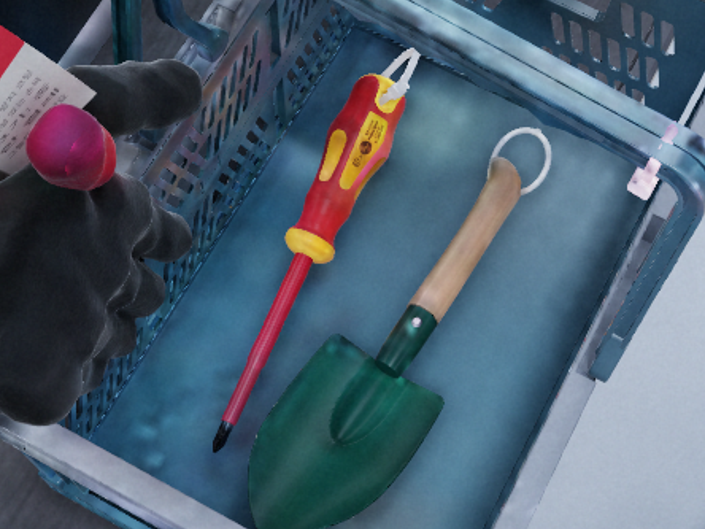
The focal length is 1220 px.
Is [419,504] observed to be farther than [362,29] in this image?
No

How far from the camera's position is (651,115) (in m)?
0.34

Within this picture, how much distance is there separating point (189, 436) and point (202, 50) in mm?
188

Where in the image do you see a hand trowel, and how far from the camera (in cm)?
(359, 455), 55.4 cm

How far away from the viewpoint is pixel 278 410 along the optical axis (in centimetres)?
55.9

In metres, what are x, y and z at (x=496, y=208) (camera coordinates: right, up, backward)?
(0.070, 0.027, -0.595)

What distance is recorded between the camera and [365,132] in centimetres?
59.6

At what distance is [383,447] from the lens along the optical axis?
21.86 inches

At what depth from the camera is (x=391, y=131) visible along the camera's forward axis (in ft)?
1.99

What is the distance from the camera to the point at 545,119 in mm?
353

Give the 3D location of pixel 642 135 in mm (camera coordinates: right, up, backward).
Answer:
(81, 36, -341)

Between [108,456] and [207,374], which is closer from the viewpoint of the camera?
[108,456]

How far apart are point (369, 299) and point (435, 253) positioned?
41mm

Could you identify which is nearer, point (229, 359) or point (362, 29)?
point (229, 359)

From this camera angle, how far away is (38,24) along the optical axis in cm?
61.6

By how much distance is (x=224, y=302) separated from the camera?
0.60m

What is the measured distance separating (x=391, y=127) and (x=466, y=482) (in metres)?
0.18

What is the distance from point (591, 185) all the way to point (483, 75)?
0.920ft
